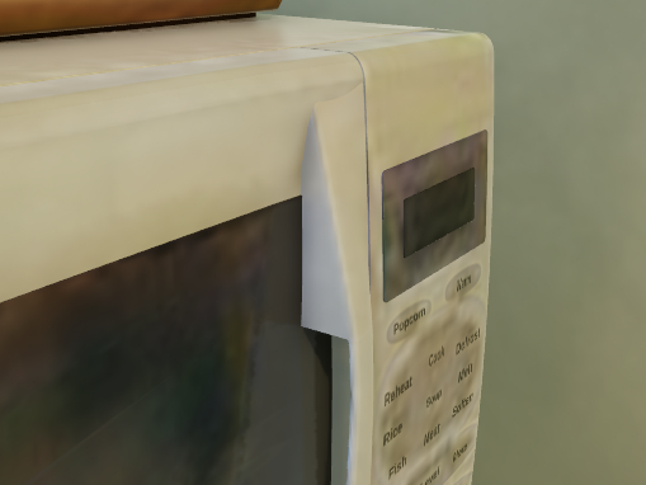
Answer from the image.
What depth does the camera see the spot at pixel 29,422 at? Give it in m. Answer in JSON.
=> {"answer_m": 0.176}
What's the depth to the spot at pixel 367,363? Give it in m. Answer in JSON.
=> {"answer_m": 0.251}
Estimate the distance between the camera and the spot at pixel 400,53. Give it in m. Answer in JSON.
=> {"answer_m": 0.274}
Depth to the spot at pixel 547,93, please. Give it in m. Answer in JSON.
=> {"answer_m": 0.446}
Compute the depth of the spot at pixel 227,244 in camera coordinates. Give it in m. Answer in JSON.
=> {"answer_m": 0.222}
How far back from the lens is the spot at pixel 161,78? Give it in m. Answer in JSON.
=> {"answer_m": 0.200}
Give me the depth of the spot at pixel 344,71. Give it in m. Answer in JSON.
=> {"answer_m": 0.248}
